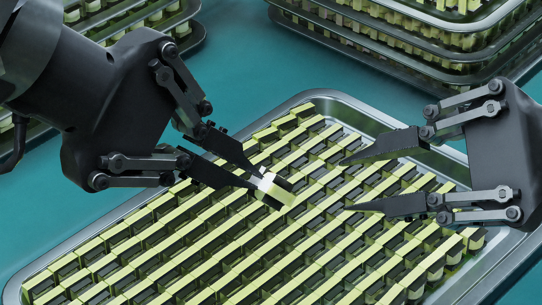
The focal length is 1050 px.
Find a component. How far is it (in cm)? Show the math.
Pixel: (276, 192)
Edge pixels: (250, 177), (293, 202)
Size in the image = √((293 − 250)² + (202 − 177)²) = 50 px
Actual size ≈ 3.0 cm
Distance from the camera = focal length × actual size ÷ size in the image = 1050 × 3.0 ÷ 50 = 63.0 cm
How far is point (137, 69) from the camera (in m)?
0.546
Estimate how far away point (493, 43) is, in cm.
94.9
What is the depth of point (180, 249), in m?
0.833
